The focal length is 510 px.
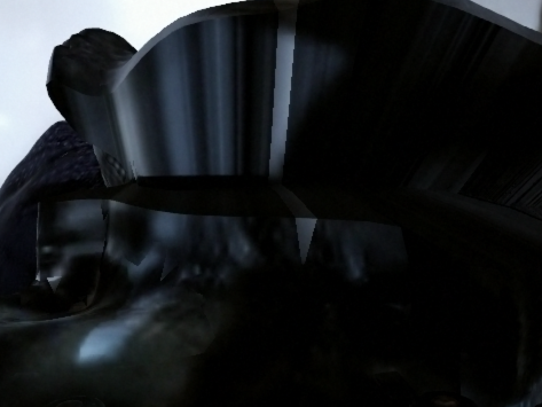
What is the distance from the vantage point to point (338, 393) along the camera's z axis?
0.111 meters

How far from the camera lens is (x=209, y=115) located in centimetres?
15.7

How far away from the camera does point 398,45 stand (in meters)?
0.151

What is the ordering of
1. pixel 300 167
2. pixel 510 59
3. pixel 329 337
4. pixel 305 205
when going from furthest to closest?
pixel 300 167, pixel 510 59, pixel 305 205, pixel 329 337

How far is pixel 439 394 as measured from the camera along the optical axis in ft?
0.302

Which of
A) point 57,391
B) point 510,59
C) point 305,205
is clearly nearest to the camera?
point 57,391

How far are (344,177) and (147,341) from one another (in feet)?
0.348

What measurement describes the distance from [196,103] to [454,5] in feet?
0.259

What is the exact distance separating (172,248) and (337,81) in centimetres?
7.5

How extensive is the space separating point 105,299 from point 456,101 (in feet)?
0.406

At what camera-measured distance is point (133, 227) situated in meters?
0.127

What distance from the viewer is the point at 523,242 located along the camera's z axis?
0.481ft

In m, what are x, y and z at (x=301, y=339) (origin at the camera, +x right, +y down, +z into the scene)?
(0.007, 0.031, 0.115)

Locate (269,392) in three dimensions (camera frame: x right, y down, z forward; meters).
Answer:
(0.000, 0.039, 0.105)

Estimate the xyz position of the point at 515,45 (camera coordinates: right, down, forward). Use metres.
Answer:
(0.073, -0.048, 0.155)

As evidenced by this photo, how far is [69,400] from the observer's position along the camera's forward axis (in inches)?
3.49

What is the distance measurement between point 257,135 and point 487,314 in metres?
0.087

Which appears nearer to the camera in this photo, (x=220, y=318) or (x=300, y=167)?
(x=220, y=318)

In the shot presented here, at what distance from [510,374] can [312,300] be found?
58 millimetres

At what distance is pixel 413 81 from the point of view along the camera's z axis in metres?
0.160

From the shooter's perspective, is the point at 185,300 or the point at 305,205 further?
the point at 305,205

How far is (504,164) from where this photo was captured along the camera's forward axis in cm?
19.5

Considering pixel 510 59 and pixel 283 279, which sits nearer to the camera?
pixel 283 279
